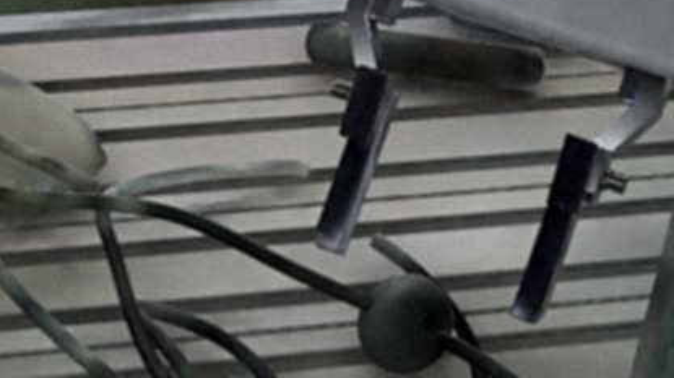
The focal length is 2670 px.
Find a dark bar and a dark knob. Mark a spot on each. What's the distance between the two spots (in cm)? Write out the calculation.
Dark bar: at (478, 65), depth ≈ 100.1 cm
Dark knob: at (418, 307), depth ≈ 86.7 cm
Difference in the image plane ≈ 7.7 cm
Depth difference = 100.1 − 86.7 = 13.4 cm
Total distance = √(difference in the image plane² + depth difference²) = √(7.7² + 13.4²) = 15.5 cm
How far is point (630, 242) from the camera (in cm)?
94.5
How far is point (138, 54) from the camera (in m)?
1.009
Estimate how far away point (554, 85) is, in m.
1.015
